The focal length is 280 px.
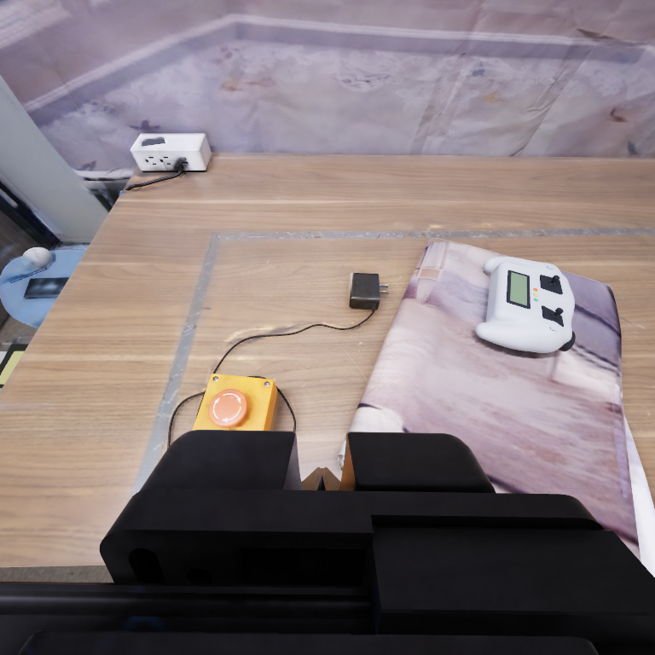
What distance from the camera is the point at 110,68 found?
1.687 ft

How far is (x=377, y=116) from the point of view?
58.3cm

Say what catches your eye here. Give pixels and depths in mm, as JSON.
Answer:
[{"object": "white controller", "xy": [535, 311], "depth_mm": 336}, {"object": "white power outlet box", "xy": [147, 157], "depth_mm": 577}, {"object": "white ball", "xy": [31, 261], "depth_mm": 1067}]

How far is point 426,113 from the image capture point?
0.579 metres

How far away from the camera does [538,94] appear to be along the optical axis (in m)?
0.555

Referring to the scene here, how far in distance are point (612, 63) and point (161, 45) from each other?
82.3 centimetres

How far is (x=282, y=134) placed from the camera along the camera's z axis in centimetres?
62.1

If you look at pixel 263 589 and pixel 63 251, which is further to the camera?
pixel 63 251

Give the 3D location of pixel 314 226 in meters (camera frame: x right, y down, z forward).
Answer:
(-0.025, -0.191, 0.525)

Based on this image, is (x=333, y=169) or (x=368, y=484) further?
(x=333, y=169)

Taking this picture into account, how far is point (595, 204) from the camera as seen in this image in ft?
1.884

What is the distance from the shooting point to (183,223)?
523 mm

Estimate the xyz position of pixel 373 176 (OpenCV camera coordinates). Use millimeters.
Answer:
(100, -333, 613)

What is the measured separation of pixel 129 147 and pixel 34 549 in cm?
73.8

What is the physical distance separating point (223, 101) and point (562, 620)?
2.521ft

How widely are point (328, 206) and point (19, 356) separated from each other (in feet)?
4.058

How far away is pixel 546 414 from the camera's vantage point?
330 mm

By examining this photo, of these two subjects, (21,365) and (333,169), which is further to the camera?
(333,169)
